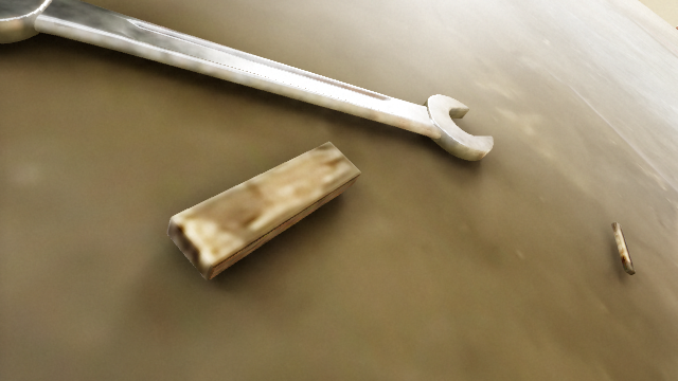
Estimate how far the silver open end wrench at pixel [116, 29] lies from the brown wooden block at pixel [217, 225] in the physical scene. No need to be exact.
They're about 3 inches apart.
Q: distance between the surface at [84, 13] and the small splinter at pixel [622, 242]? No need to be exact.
Straight line: 9 inches.
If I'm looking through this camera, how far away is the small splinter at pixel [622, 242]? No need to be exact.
7 inches or so.
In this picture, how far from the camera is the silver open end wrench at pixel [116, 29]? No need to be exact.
It's roughly 5 inches from the lens.
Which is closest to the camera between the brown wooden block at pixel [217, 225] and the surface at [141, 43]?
It's the brown wooden block at pixel [217, 225].
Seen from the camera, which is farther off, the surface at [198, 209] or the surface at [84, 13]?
Looks like the surface at [84, 13].
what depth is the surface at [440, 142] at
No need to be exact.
7 inches from the camera.
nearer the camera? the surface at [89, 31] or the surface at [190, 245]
The surface at [190, 245] is the nearer one.
